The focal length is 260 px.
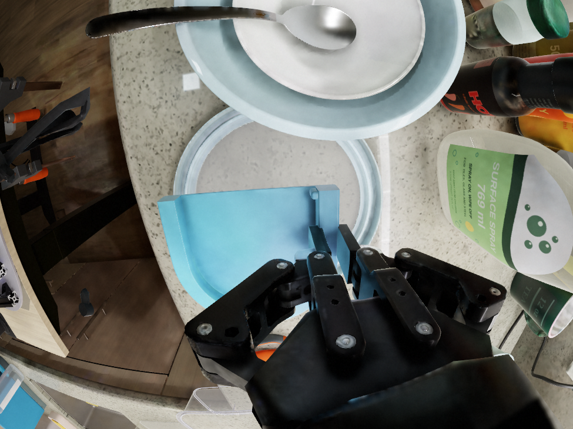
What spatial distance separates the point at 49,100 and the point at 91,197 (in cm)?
63.4

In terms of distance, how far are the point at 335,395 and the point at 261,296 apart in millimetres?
51

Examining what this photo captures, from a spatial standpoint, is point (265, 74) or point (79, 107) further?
point (79, 107)

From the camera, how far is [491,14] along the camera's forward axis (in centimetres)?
12.3

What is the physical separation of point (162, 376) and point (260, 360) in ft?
2.004

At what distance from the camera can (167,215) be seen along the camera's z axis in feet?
0.499

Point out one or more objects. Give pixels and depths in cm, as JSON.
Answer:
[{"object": "spice jar", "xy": [493, 26], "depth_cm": 12.8}, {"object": "spray bottle", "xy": [478, 194], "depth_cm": 16.3}, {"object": "silver spoon", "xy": [315, 32], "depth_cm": 16.9}]

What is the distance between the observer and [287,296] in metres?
0.118

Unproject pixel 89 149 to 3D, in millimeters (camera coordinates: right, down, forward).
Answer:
(-1000, -332, 1022)

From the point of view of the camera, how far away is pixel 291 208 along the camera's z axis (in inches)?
6.49

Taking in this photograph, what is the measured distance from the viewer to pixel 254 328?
0.339 ft

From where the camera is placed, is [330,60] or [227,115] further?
[227,115]

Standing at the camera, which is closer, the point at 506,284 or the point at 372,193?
the point at 372,193

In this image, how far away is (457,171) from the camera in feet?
0.611

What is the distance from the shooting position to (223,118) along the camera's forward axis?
0.205m

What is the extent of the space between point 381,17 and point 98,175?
4.538 feet

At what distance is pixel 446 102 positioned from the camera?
0.191m

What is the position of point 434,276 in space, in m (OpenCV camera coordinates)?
(0.066, 0.028, 0.102)
